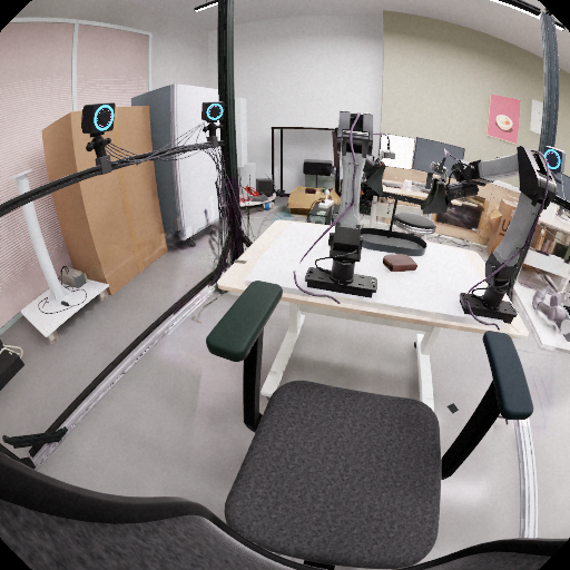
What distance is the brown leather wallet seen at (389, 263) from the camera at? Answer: 799 mm
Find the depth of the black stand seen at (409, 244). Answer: 978 mm
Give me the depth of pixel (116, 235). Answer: 1695 mm
